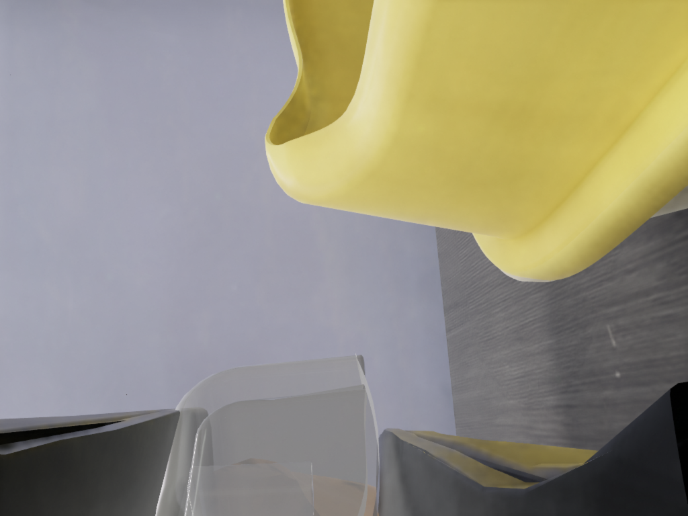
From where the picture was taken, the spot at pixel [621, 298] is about 33 centimetres away.
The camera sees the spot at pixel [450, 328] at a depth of 57 centimetres.
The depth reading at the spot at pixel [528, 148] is 17 centimetres.
